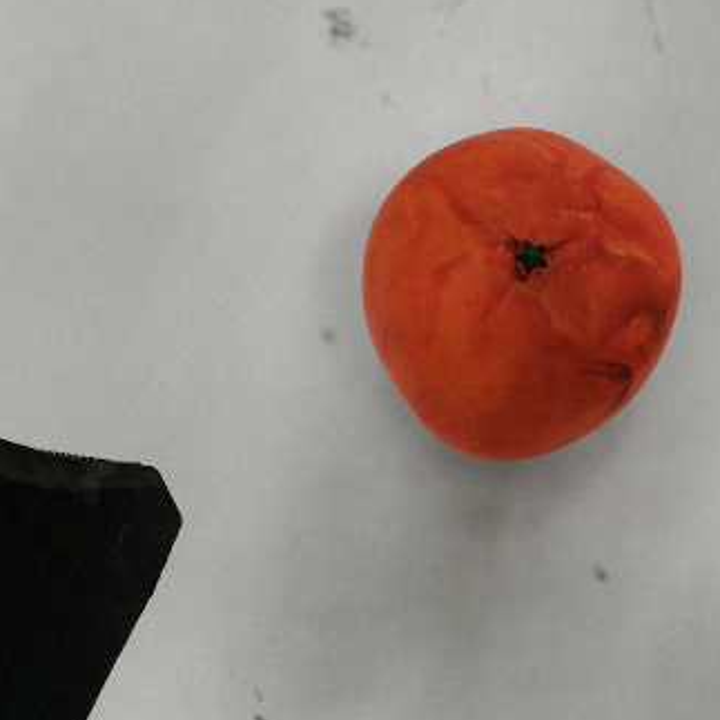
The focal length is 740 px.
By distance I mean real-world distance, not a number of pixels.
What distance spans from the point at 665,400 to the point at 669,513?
0.03 meters

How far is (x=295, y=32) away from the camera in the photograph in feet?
0.65

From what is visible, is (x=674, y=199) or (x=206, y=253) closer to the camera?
(x=674, y=199)

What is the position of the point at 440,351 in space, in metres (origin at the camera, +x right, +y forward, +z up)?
(0.014, 0.125, 0.002)

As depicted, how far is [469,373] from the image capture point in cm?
12.4

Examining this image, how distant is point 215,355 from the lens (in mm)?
198

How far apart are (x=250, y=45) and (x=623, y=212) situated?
130 mm

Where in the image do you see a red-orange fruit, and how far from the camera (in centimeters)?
[487, 326], 12.0 centimeters

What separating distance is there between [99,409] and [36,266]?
48 millimetres

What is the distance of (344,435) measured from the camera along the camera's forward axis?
0.19 m

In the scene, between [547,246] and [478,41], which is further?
[478,41]

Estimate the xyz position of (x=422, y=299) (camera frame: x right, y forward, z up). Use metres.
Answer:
(0.011, 0.125, 0.010)

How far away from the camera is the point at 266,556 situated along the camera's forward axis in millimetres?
194

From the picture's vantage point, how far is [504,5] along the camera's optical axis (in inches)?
7.42

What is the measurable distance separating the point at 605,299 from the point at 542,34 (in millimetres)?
107

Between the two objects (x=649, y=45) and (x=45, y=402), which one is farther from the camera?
(x=45, y=402)

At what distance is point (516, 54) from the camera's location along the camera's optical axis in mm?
187

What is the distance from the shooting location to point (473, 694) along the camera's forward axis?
0.601ft
